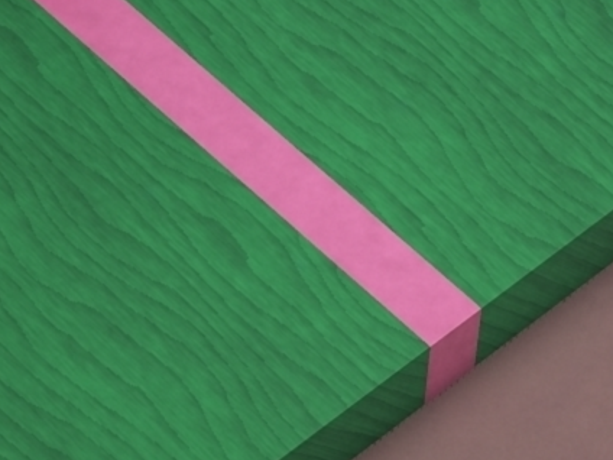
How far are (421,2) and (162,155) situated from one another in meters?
0.067

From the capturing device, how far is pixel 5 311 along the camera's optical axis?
97.4 centimetres

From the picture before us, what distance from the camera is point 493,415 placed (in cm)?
99.0

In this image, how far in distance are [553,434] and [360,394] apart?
0.045 meters

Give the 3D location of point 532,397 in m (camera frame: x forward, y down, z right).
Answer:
(0.993, 0.033, 0.045)

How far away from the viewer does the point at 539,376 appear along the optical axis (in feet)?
3.267

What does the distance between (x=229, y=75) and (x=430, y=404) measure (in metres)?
0.081

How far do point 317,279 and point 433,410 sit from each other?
1.40 inches

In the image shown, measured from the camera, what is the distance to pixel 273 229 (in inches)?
38.96

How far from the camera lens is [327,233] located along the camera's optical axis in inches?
38.95

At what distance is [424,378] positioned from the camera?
98.1 centimetres

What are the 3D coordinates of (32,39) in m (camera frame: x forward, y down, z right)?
(1.016, -0.039, -0.056)

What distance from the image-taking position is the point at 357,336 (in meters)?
0.974

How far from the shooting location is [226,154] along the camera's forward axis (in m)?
1.000

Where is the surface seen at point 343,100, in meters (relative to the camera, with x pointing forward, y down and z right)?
(1.010, -0.026, 0.007)

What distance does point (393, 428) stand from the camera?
0.987 metres
